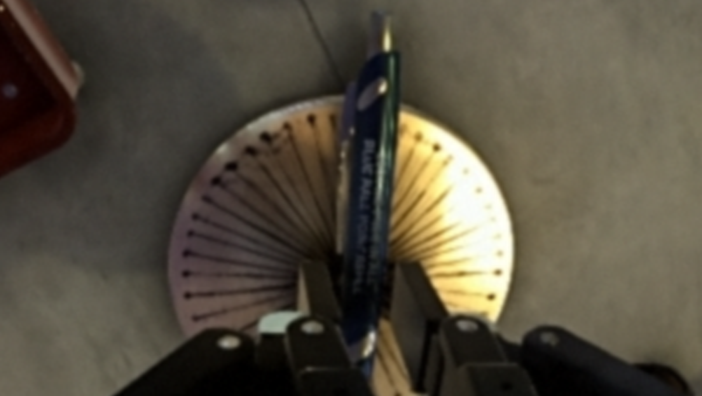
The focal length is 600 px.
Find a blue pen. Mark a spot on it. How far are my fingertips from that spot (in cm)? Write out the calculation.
Where the fingertips would meet: pixel (358, 292), depth ≈ 17.4 cm
Blue pen: pixel (380, 127), depth ≈ 14.6 cm
Forward = object depth - fingertip depth = 14.6 - 17.4 = -2.8 cm
Right of the fingertips ≈ 0.2 cm
Down from the fingertips ≈ -4.2 cm
Total distance = √(forward² + right² + down²) = √((-2.8)² + 0.2² + (-4.2)²) = 5.1 cm
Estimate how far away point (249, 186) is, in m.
0.163
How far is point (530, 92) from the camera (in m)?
0.160
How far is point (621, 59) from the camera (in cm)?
15.6
